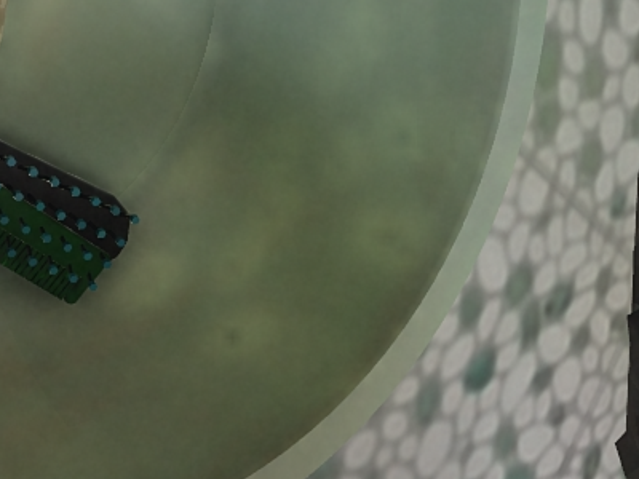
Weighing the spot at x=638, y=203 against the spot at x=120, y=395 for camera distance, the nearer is the spot at x=638, y=203.
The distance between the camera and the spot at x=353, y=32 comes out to 49.5 centimeters.
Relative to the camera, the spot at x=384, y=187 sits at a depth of 47.1 centimeters.
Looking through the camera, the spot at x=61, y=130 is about 47.3 centimeters away.
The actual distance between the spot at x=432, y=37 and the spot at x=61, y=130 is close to 15.0 centimeters.
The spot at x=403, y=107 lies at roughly 47.6 centimeters from the camera.
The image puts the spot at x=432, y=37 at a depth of 46.9 centimeters.
